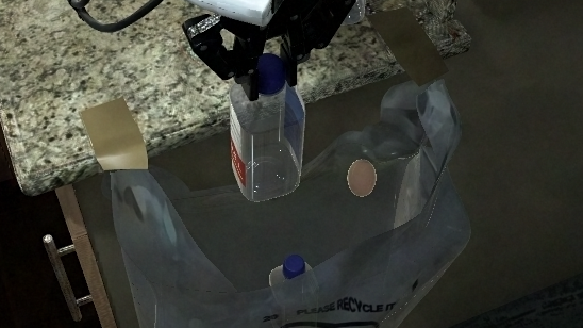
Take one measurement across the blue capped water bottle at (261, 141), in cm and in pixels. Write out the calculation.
True span ≈ 7.1 cm
Opposite edges: (230, 142), (304, 140)
Span in pixels = sqrt((304 - 230)^2 + (142 - 140)^2) = 74 px
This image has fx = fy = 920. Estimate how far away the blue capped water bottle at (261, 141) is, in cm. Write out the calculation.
Distance from the camera = focal length * true span / span in pixels = 920 * 7.1 / 74 = 88.3 cm
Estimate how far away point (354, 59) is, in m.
0.994
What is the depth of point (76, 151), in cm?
91.2
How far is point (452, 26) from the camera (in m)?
1.027
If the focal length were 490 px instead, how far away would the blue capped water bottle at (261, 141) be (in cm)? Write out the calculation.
Distance from the camera = focal length * true span / span in pixels = 490 * 7.1 / 74 = 47.0 cm
